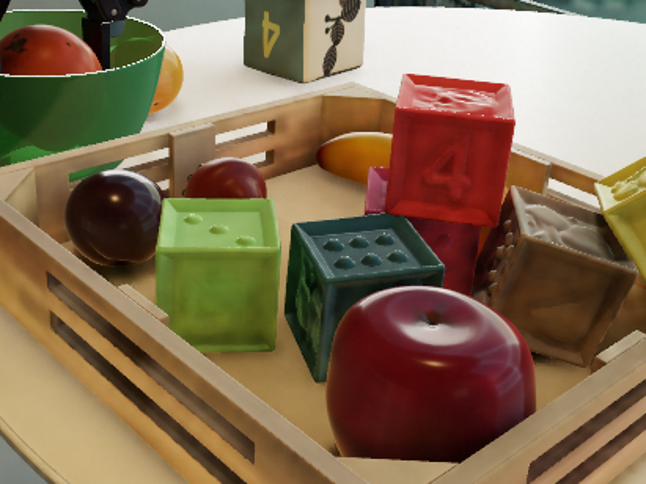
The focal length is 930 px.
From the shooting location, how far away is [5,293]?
1.461 feet

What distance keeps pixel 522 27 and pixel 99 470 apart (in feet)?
2.557

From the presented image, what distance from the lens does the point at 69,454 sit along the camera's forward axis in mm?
367

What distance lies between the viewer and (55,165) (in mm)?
483

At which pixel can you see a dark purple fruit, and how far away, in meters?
[101,212], 0.456 meters

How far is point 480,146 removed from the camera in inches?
16.63

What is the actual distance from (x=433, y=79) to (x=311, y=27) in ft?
1.064

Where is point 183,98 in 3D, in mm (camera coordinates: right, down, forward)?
(-113, -116, 741)

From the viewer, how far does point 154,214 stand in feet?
1.535

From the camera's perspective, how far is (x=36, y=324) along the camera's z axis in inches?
16.79

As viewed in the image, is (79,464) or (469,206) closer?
(79,464)

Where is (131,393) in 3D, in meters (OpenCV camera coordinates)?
(-0.078, 0.062, 0.379)

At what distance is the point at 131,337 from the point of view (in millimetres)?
358

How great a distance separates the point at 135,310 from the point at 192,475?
0.066 meters

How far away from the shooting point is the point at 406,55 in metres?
0.883

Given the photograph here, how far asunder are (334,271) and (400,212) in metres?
0.058

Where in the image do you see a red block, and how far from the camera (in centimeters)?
(426,153), 42.7 centimeters

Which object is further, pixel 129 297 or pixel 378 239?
pixel 378 239

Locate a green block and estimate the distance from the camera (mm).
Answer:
(209, 250), 396 mm

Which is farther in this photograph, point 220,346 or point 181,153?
point 181,153
